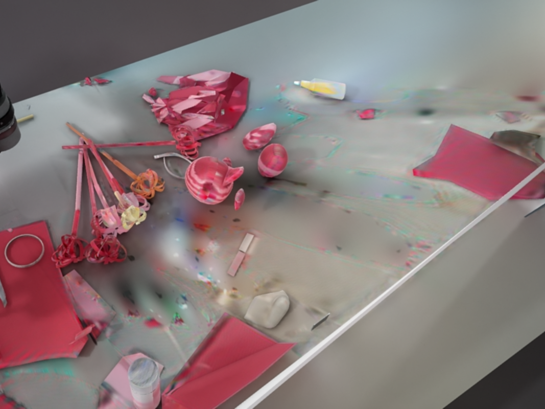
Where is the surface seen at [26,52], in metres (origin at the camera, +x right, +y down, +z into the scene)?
(-1.079, -0.668, 2.656)

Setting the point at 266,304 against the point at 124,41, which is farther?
the point at 124,41

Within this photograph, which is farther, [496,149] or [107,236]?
[496,149]

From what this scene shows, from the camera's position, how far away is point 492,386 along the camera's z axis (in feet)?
7.148

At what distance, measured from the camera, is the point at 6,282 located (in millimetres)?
1341

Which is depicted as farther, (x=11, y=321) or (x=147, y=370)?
(x=11, y=321)

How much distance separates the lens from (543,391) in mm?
2197

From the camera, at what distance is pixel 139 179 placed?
1.487 meters

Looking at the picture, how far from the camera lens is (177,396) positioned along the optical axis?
48.79 inches

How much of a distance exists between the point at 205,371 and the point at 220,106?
0.704 meters

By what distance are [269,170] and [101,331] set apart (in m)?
0.564

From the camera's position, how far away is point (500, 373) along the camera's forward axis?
2.209 m

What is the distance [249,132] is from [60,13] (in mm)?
1654

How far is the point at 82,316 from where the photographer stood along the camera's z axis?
133.1 cm

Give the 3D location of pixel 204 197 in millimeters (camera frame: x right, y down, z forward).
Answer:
(-165, -17, 1449)

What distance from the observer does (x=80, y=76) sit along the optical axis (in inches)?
103.60

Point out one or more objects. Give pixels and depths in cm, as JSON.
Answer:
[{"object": "red paper flower", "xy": [103, 249], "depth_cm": 134.1}, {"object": "folded red paper sheet", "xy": [206, 383], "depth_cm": 125.9}, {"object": "large red sheet", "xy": [43, 296], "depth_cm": 133.0}]

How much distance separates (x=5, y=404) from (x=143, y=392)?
1.056ft
